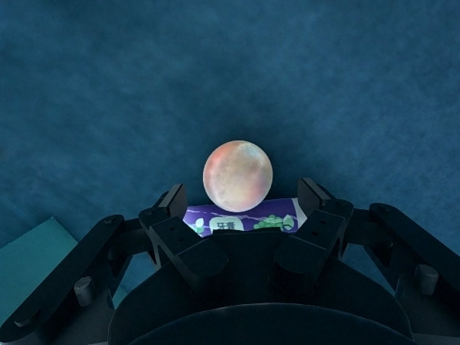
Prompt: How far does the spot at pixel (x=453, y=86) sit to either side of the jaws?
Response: right 201 millimeters

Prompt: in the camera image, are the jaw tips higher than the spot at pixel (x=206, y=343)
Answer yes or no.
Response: yes

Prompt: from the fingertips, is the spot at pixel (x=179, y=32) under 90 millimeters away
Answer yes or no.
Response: no

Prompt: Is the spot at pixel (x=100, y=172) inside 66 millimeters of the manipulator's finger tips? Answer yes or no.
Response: no

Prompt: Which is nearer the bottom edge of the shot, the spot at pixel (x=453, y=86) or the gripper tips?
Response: the gripper tips

